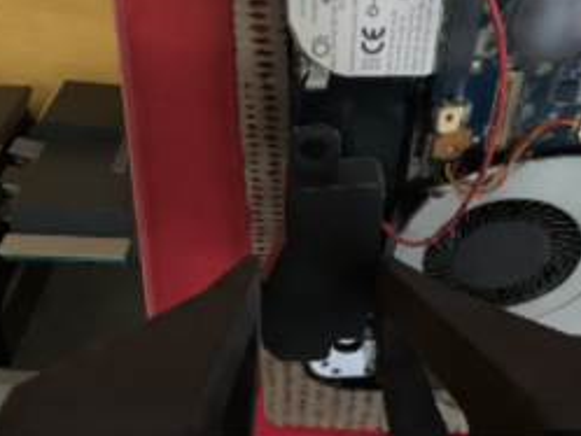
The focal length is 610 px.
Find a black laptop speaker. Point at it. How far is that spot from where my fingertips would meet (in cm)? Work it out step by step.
Where the fingertips would meet: pixel (317, 279), depth ~ 13.4 cm
Black laptop speaker: pixel (302, 308), depth ~ 13.6 cm
Forward = object depth - fingertip depth = 13.6 - 13.4 = 0.2 cm
Right of the fingertips ~ -0.3 cm
Down from the fingertips ~ 0.7 cm
Total distance = sqrt(forward**2 + right**2 + down**2) = sqrt(0.2**2 + (-0.3)**2 + 0.7**2) = 0.8 cm
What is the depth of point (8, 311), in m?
1.09
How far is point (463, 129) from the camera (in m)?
0.15
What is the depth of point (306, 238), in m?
0.12
